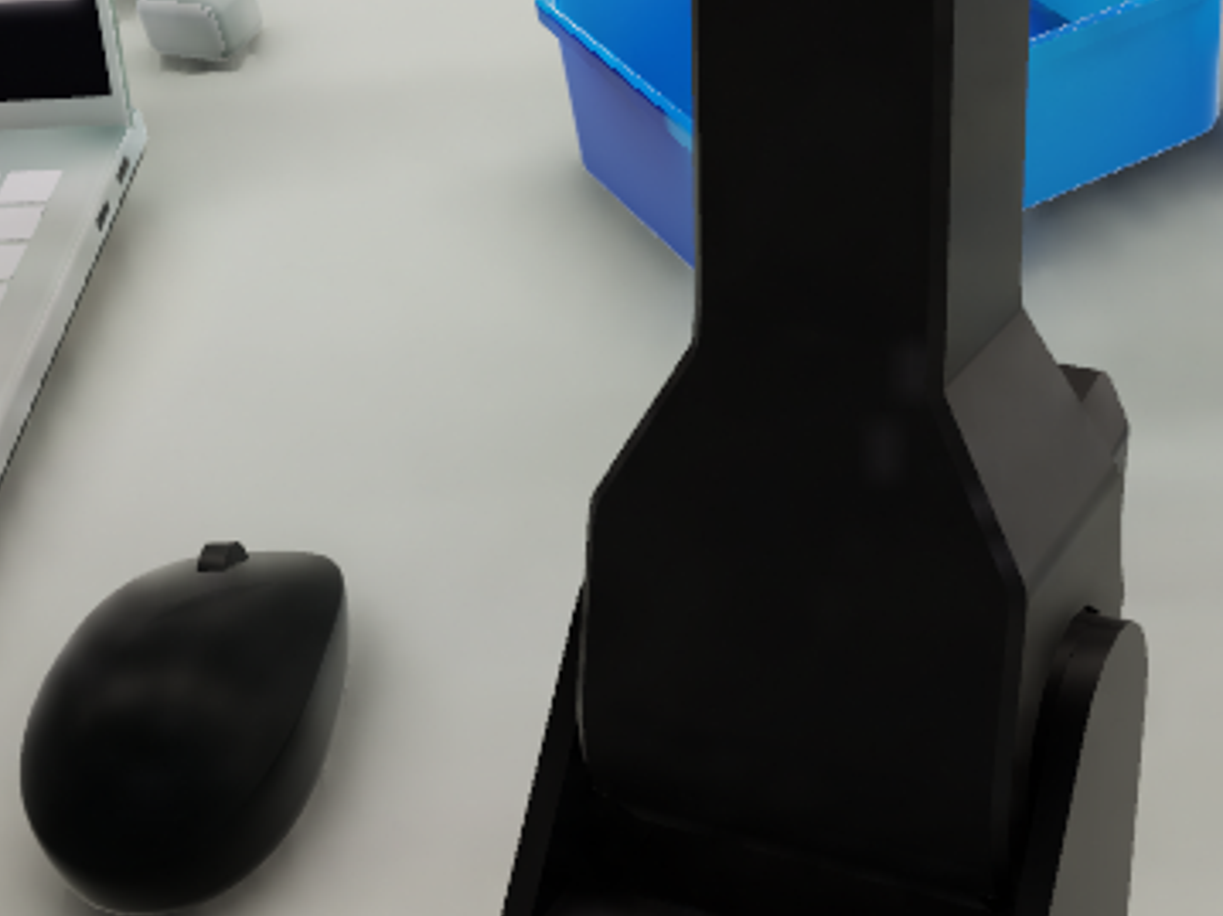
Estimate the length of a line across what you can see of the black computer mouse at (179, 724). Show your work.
True span ≈ 6.1 cm
Edges: (37, 689), (326, 761)
Span in pixels = √((326 - 37)² + (761 - 689)²) = 298 px
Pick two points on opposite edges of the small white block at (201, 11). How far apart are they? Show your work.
True span ≈ 4.0 cm
Edges: (137, 11), (261, 11)
Span in pixels = 261 - 137 = 124 px
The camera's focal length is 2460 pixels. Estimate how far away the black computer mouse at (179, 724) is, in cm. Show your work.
Depth = focal length · true span / span in pixels = 2460 · 6.1 / 298 = 50.4 cm
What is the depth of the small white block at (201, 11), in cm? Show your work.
Depth = focal length · true span / span in pixels = 2460 · 4.0 / 124 = 79.4 cm
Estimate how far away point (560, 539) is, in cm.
58.3
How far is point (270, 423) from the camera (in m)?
0.634
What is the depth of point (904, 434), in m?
0.340
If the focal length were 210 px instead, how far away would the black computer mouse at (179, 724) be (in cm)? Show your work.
Depth = focal length · true span / span in pixels = 210 · 6.1 / 298 = 4.3 cm
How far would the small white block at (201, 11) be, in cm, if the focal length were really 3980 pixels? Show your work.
Depth = focal length · true span / span in pixels = 3980 · 4.0 / 124 = 128.4 cm
